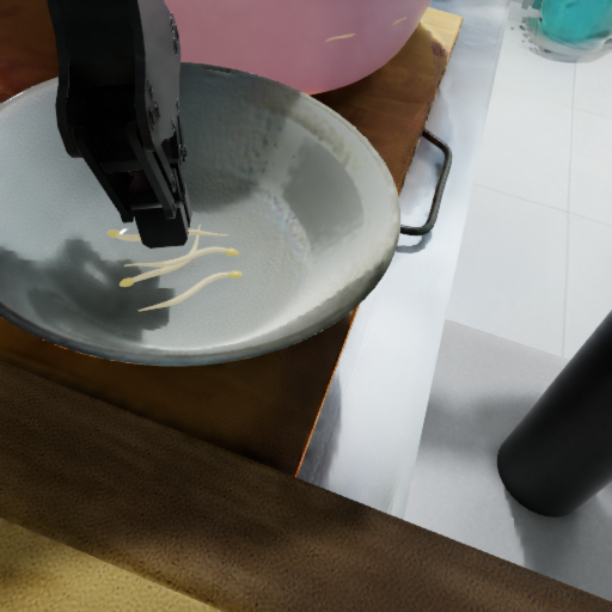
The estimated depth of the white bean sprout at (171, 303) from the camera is 24.9 centimeters.
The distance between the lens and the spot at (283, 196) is 28.3 centimeters.
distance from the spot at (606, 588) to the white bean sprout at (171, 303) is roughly 76.7 centimeters
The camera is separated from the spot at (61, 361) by 23.8 centimeters.
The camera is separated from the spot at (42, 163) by 25.1 centimeters.
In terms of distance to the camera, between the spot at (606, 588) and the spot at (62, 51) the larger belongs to the spot at (606, 588).
